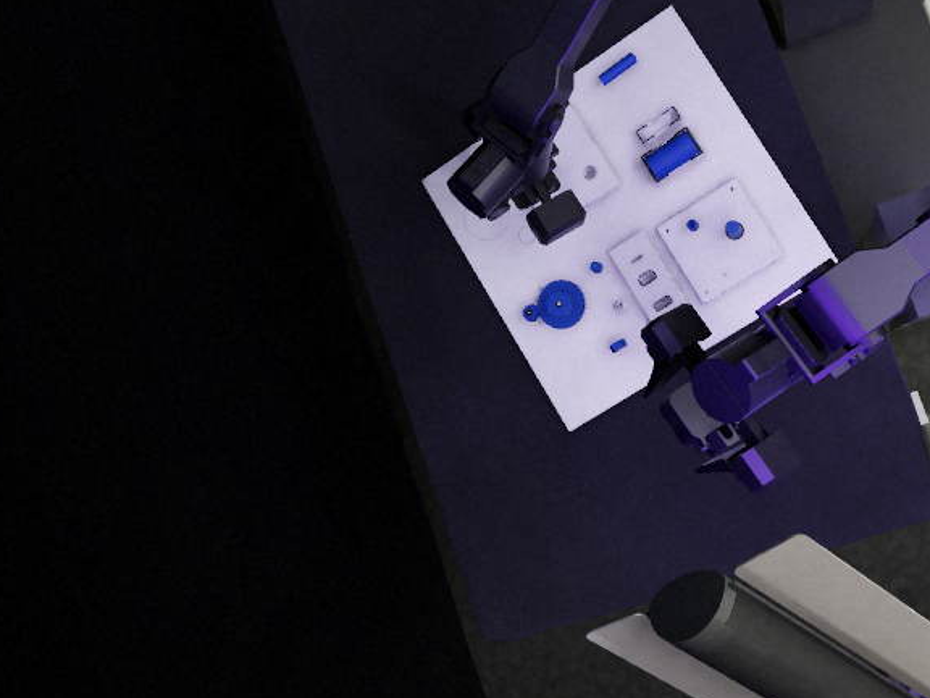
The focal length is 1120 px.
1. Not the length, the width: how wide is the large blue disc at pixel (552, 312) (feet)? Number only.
0.2
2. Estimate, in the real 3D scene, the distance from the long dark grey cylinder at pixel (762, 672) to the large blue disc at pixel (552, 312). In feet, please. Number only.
2.9
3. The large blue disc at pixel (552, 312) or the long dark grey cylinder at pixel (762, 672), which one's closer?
long dark grey cylinder
